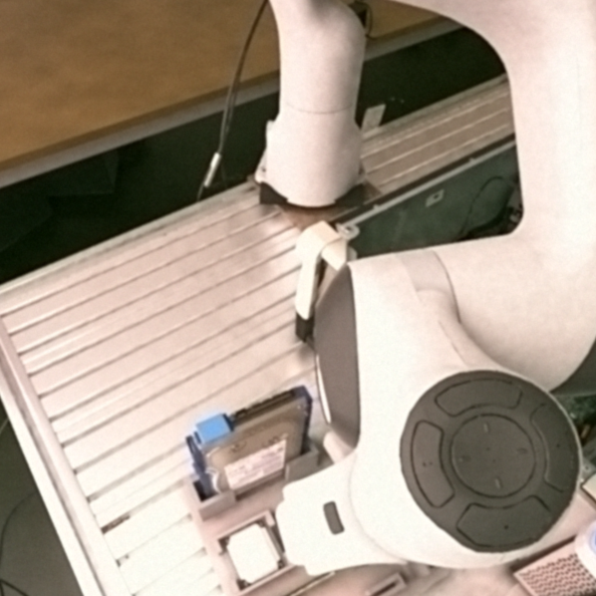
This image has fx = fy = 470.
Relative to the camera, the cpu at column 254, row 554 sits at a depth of 43 centimetres.
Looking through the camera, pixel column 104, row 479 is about 49 centimetres away.
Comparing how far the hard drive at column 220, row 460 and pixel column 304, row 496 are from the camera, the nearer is pixel column 304, row 496.
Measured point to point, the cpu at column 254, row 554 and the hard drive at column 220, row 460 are 12 centimetres apart.
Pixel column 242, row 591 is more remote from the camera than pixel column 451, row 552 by 22 centimetres.
